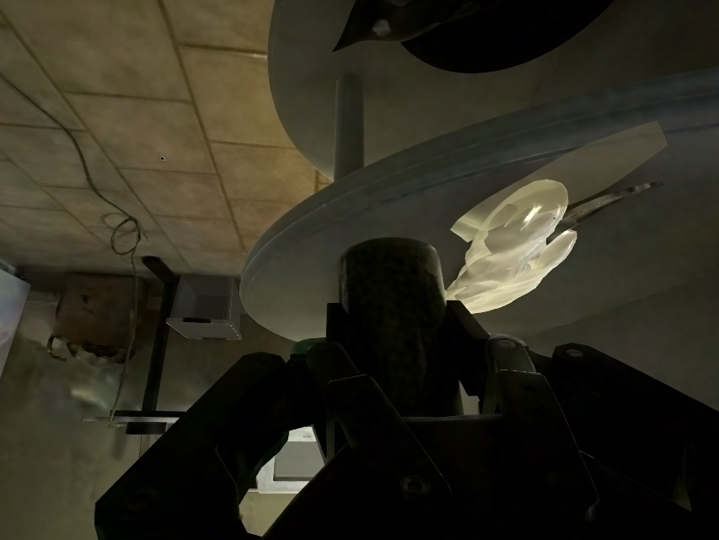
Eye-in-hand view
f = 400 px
Question: Which sits closer to the camera, the point at (x=383, y=24) or the grey box @ (x=217, y=315), in this frame?
Answer: the point at (x=383, y=24)

Question: I need to know if the crumpled plastic packet @ (x=518, y=221) is closer than 0.3 m to the camera.
Answer: yes

Question: Please give distance of the crumpled plastic packet @ (x=518, y=221) from the point at (x=383, y=24).
Answer: approximately 0.199 m

Question: Depth to the point at (x=639, y=315), please.
Answer: approximately 0.309 m

Question: How far off is the point at (x=199, y=126) from the grey box @ (x=217, y=315)?
Answer: approximately 1.200 m

